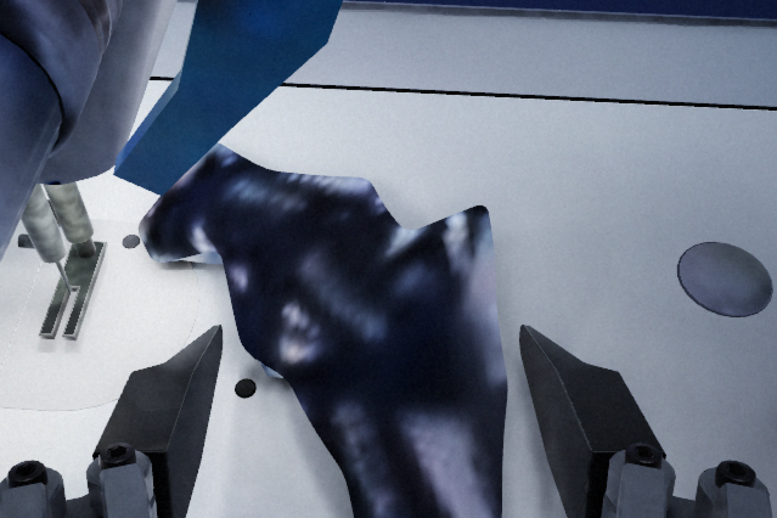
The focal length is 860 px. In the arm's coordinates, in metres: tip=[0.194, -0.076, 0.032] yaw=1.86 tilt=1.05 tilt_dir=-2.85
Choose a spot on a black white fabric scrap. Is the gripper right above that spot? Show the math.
Black white fabric scrap: at (311, 277)
Going straight down, the gripper lands at: (370, 344)
Offset right in the picture ~ -0.014 m
Offset up in the picture ~ 0.010 m
Picture right, in the arm's axes = (cos(yaw), sin(yaw)) = (cos(1.86), sin(1.86)) = (-0.285, 0.958)
Picture up, in the arm's axes = (-sin(yaw), cos(yaw)) = (-0.958, -0.285)
Move = offset right * picture right + offset up * picture up = -0.014 * (-0.285, 0.958) + 0.010 * (-0.958, -0.285) = (-0.006, -0.016) m
Goal = tip + move = (0.194, -0.076) + (-0.006, -0.016) = (0.188, -0.092) m
Distance to move = sqrt((-0.006)**2 + (-0.016)**2) = 0.017 m
Lined up (within 0.02 m)? 0.017 < 0.02, so yes
